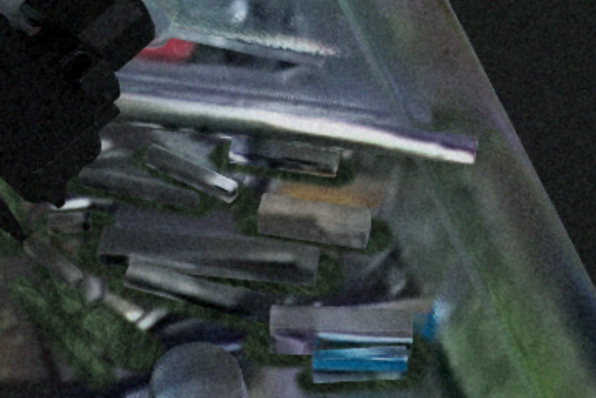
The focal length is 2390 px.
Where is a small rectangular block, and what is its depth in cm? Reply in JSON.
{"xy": [365, 362], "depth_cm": 119.6}
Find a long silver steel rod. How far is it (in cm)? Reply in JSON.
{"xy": [212, 115], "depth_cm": 131.0}
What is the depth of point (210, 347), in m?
1.160
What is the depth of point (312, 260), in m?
1.248
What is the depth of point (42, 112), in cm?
110.1
